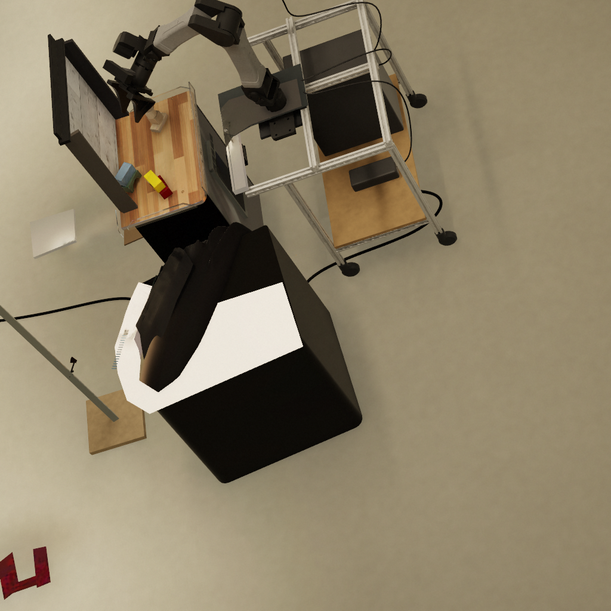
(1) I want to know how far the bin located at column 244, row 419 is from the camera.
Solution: 459 cm
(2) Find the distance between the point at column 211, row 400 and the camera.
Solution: 448 cm
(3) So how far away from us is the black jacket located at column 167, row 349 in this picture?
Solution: 448 cm
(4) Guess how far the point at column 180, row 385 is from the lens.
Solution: 444 cm
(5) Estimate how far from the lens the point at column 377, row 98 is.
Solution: 460 cm
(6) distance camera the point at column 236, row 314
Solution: 449 cm
